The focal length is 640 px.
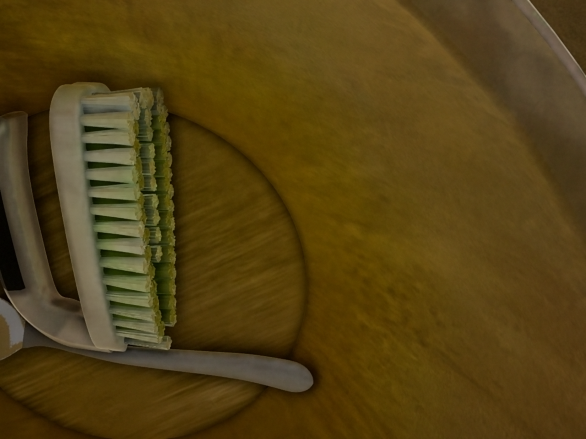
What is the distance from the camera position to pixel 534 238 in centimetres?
13.5

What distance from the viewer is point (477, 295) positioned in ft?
0.579

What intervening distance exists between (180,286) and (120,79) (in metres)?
0.089

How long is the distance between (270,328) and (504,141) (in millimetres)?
174

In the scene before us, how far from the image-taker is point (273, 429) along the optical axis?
0.894 ft

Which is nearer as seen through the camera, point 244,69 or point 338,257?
point 244,69

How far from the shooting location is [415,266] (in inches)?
7.95

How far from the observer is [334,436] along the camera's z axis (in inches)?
9.83

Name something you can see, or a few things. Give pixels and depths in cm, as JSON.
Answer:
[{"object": "white brush", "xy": [125, 303], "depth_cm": 23.2}]

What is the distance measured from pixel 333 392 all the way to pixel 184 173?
0.105 m

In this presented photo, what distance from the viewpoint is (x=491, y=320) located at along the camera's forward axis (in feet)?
0.571

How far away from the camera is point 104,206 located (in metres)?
0.213

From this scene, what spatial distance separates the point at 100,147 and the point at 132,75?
3.1cm

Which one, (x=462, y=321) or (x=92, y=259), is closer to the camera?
(x=462, y=321)

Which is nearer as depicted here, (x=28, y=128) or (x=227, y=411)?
(x=28, y=128)

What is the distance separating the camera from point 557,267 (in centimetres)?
13.2

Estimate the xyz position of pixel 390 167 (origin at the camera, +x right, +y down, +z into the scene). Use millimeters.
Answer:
(28, -15, 182)

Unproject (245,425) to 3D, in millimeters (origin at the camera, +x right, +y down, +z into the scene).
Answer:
(-21, 91, 281)
